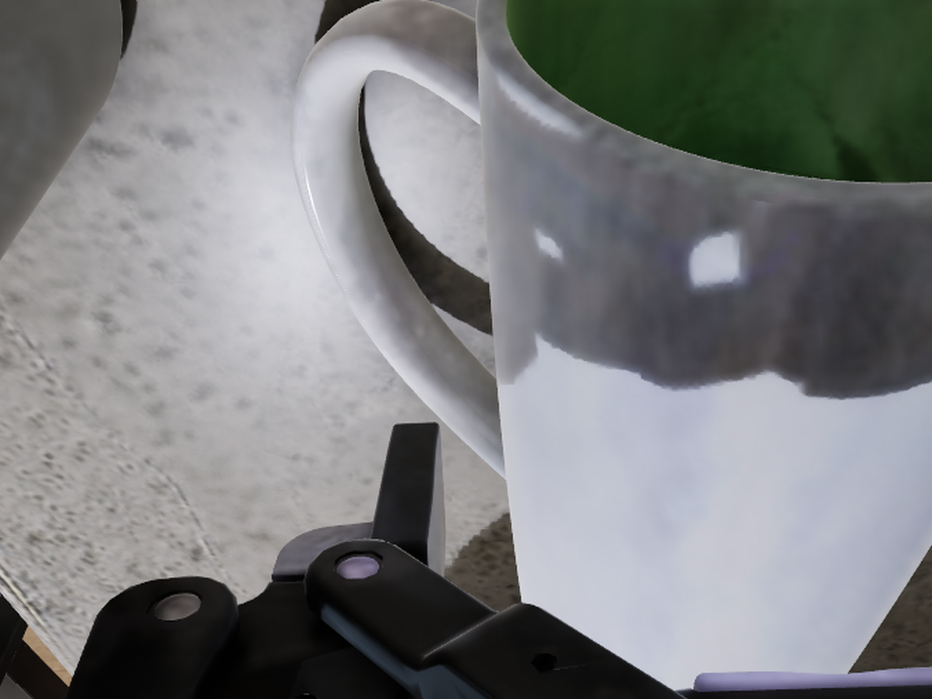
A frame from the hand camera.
Input: The surface at (x=200, y=331), left of the hand or right of it?
Output: Left.
Input: What's the horizontal offset of the surface at (x=197, y=195) from the tool tip in this view? Round it.
Output: 4 in to the left.
Input: How much up-down offset separates the surface at (x=767, y=69) from the TCP's approach line in the tool frame? Round it.
Output: 2 in up.
Input: I want to point straight at the surface at (x=197, y=195). In my camera view, up or down?
Output: Up.
Input: I need the approach-axis distance from the fingertips to the surface at (x=767, y=69). Round it.
Output: Approximately 1 in.
Input: would 4 in of forward travel leave the gripper short of the surface at (x=200, y=331)
Output: No.
